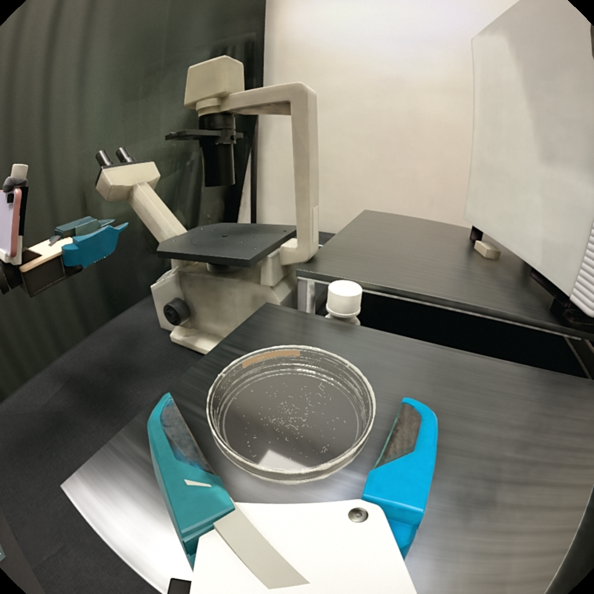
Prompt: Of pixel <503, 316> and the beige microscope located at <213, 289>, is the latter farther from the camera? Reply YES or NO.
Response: YES

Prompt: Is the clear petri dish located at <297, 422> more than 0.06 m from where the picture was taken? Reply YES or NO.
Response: YES

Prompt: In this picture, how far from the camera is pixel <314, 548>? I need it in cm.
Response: 6.4

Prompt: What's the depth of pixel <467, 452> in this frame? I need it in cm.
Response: 13.3

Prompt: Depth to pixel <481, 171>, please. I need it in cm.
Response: 42.9

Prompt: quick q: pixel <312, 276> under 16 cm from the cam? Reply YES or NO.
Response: NO

